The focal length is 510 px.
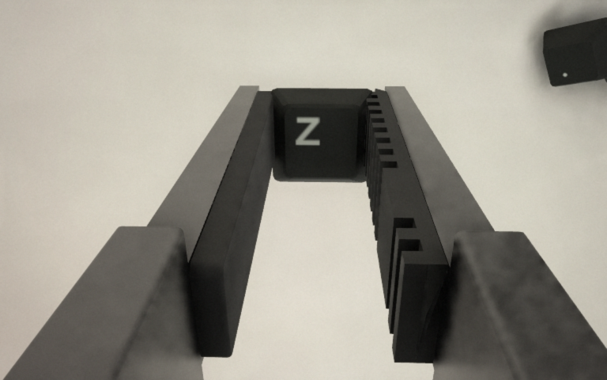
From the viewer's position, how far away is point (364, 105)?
0.087 metres

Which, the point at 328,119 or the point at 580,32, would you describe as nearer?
the point at 328,119

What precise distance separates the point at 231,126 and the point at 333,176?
0.023 meters

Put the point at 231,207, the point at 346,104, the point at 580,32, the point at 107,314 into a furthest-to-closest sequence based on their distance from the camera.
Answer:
the point at 580,32 → the point at 346,104 → the point at 231,207 → the point at 107,314

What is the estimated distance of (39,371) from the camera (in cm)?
3.0

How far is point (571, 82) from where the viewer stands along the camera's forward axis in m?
0.155

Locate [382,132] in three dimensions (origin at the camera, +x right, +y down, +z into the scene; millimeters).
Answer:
(11, -8, 74)

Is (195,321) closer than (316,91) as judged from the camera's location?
Yes

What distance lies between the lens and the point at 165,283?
3.9cm

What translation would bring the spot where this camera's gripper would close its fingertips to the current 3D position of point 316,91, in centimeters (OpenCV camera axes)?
(-0.1, -0.4, -0.7)

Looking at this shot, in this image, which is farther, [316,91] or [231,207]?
[316,91]

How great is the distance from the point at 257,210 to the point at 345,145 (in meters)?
0.025

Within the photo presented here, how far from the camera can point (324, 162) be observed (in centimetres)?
9.0

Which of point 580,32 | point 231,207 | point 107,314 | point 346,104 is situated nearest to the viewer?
point 107,314

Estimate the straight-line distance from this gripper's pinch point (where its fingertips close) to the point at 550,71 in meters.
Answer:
0.096

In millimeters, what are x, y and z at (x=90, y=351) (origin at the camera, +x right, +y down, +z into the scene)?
(-13, 10, 31)

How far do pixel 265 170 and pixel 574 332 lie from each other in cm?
5.4

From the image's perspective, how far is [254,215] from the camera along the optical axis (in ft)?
0.219

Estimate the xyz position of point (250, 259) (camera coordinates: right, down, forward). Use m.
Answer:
(-0.007, 0.009, 0.064)

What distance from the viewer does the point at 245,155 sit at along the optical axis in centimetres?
6.7

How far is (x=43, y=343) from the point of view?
0.032m

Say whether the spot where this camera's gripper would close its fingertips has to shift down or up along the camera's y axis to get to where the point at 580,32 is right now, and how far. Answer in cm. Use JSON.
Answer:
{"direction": "up", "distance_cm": 3.2}

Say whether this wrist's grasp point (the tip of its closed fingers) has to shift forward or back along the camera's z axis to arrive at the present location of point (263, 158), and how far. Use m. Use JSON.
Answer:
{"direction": "back", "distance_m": 0.019}

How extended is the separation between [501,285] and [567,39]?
13.9 centimetres

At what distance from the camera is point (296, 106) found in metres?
0.085
